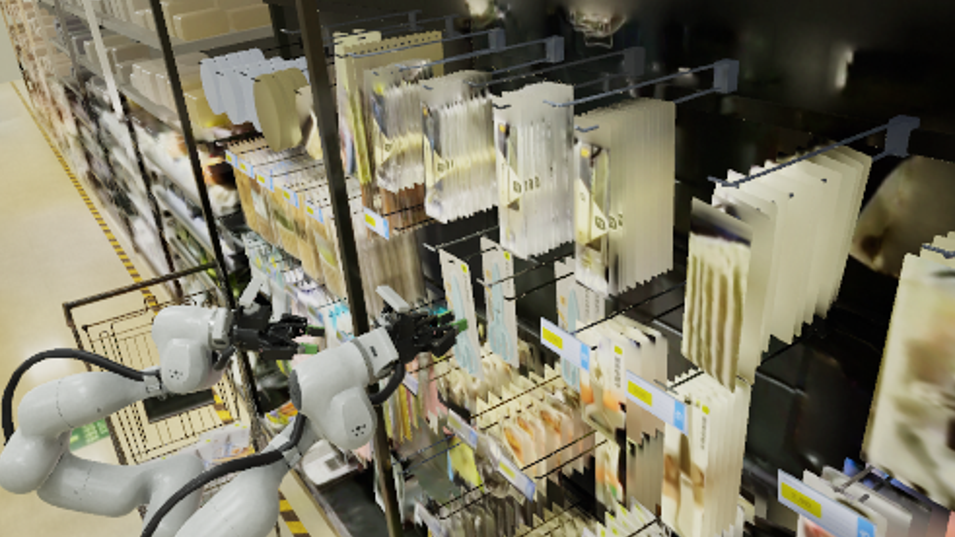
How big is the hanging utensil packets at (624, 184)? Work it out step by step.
True size ~ 27.6 cm
Endpoints: (624, 99), (624, 291)
Size in the image = 291 - 99 = 192 px
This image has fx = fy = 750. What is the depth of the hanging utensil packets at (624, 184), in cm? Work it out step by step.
Distance = focal length * true size / size in the image = 750 * 27.6 / 192 = 107.8 cm
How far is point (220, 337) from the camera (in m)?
1.473
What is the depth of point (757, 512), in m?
1.305
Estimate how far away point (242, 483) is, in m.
1.244
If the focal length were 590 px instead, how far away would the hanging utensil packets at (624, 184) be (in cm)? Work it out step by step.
Distance = focal length * true size / size in the image = 590 * 27.6 / 192 = 84.8 cm
